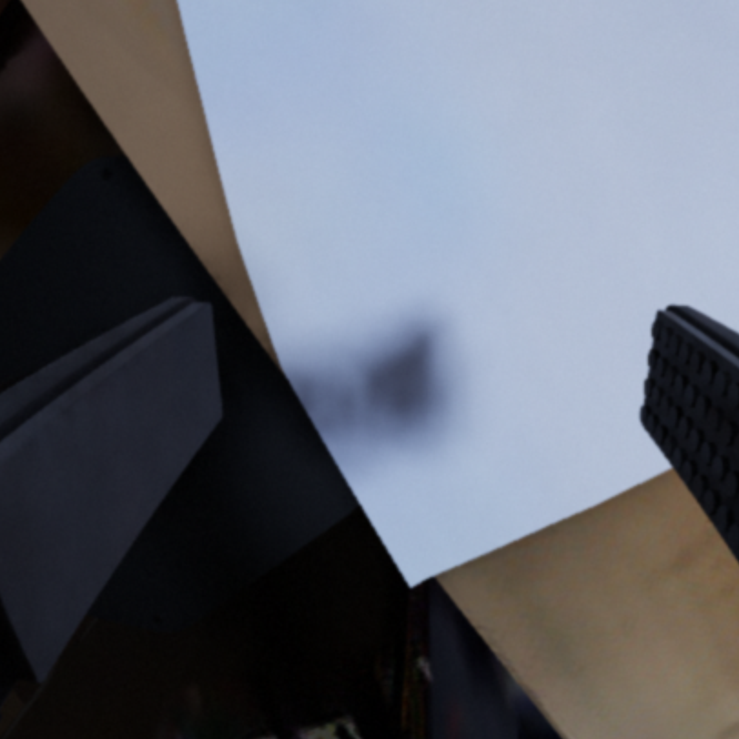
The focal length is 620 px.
What's the range from the camera to point column 166, row 404?
1. 3.9cm
2. 1.9cm
3. 0.9cm
4. 8.0cm
=> 4. 8.0cm
How much distance separates the camera from point column 588, row 70?
1. 43.6cm
2. 93.9cm
3. 202.6cm
4. 20.2cm
=> 4. 20.2cm
Quick one: point column 208, row 354 or point column 639, row 84, which is farther out from the camera?
1. point column 208, row 354
2. point column 639, row 84
=> 2. point column 639, row 84
Find the depth of point column 417, row 379.
1. 23.0cm
2. 49.8cm
=> 1. 23.0cm
So how far is point column 647, row 148 from point column 639, row 84?
1. 1.3cm
2. 2.5cm
=> 2. 2.5cm
Quick one: depth of point column 494, row 102?
1. 20.8cm
2. 11.4cm
3. 38.0cm
4. 6.3cm
=> 1. 20.8cm
